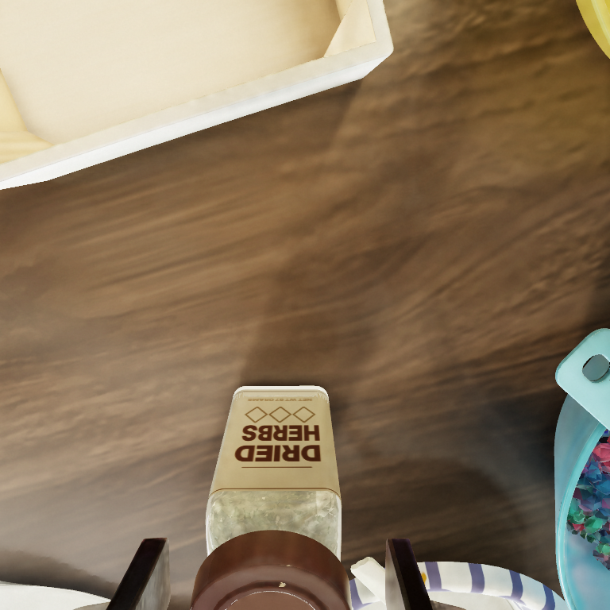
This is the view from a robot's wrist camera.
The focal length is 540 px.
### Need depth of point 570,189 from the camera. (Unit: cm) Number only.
21.5

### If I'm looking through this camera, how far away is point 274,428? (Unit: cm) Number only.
20.2

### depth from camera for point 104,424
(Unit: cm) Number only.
24.3

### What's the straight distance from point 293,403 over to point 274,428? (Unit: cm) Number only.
2.1

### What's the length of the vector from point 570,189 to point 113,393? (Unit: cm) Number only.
21.1

